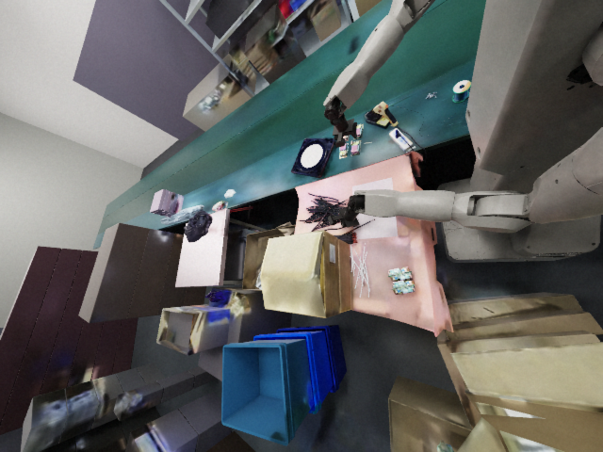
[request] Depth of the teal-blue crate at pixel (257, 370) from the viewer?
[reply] approx. 53.1 inches
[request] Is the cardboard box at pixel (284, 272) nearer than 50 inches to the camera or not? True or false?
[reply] true
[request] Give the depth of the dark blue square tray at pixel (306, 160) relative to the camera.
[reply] approx. 48.5 inches
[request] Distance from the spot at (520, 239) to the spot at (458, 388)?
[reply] approx. 29.6 inches
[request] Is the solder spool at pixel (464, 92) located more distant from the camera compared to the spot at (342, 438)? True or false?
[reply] false
